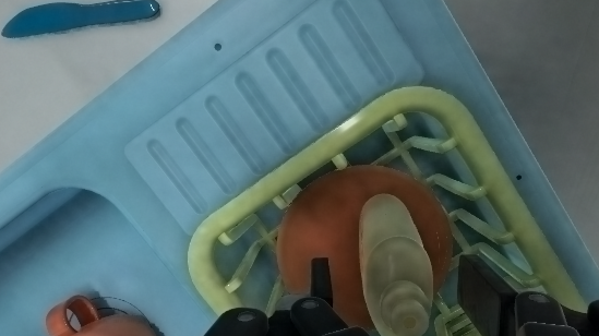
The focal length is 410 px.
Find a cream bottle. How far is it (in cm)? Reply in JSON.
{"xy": [380, 260], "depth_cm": 16.2}
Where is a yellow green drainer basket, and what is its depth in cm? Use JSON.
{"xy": [407, 97], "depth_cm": 16.4}
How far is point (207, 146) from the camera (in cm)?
17.7
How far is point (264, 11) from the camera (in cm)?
16.6
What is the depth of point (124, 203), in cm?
18.6
